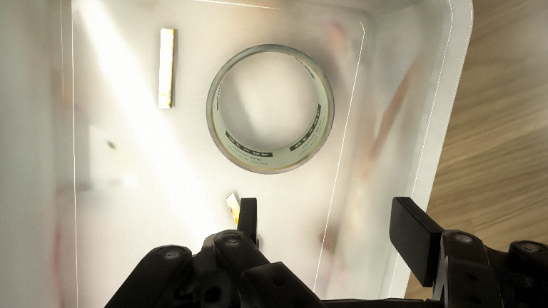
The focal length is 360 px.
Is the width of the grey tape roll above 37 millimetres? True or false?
true
